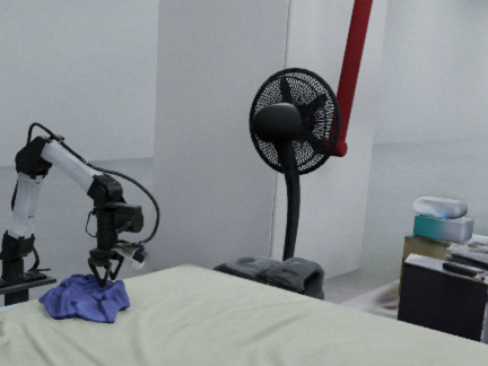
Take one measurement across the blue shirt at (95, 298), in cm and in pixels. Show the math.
Physical span ≈ 23.3 cm
Endpoints: (44, 294), (129, 301)
Span in the image = √((129 − 44)² + (301 − 294)²) = 85 px
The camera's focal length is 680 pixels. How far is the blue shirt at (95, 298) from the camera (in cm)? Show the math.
Distance = focal length × physical span ÷ span in the image = 680 × 23.3 ÷ 85 = 186.4 cm
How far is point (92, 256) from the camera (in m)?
1.847
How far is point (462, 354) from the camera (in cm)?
169.1
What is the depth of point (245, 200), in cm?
367.8
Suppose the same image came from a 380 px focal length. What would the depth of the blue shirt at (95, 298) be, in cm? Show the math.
Distance = focal length × physical span ÷ span in the image = 380 × 23.3 ÷ 85 = 104.2 cm
